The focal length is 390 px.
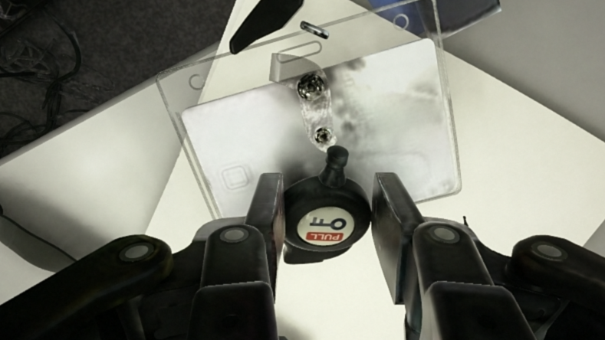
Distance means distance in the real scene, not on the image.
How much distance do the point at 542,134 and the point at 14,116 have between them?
43.90 inches

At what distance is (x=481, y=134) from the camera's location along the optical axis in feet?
0.60

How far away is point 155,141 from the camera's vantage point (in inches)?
7.54

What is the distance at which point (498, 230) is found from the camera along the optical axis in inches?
7.96

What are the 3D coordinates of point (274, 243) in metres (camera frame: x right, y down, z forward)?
(-0.007, 0.017, 0.091)

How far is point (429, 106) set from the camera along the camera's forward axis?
13.0cm

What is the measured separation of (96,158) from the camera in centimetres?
19.5

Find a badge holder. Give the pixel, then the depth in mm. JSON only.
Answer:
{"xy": [399, 116], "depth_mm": 130}

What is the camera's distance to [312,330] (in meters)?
0.23

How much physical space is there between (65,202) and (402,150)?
6.87 inches

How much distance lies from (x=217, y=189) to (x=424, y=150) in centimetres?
7.3

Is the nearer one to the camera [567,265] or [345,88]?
[567,265]

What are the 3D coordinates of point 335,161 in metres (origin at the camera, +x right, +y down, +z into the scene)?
(0.009, -0.003, 0.111)

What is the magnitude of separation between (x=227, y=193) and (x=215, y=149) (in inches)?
0.63

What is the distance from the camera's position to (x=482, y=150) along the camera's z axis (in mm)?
185

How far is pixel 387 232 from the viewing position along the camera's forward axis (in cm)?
10.0

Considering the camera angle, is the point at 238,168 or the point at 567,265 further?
the point at 238,168

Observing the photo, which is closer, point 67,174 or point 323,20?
point 323,20
